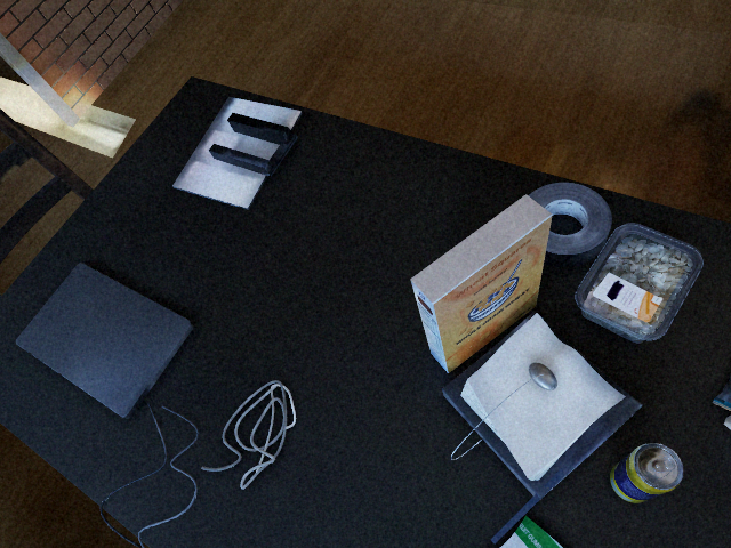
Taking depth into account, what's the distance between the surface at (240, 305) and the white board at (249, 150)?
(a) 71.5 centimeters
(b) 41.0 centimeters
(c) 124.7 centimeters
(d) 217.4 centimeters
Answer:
b
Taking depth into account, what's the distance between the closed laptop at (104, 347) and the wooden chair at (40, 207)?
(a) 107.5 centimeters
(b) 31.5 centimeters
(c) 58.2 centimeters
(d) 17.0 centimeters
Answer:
c
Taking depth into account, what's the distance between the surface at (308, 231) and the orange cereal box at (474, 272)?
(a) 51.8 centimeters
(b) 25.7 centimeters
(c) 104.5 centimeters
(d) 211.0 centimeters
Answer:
a
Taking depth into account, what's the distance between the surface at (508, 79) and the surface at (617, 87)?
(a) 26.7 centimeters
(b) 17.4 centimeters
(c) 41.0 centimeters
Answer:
c
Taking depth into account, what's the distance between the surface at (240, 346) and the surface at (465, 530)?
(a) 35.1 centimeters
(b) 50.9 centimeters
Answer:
b
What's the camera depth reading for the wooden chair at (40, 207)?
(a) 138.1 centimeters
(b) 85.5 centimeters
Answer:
a
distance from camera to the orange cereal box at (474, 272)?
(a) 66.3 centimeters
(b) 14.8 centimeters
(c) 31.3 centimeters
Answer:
a
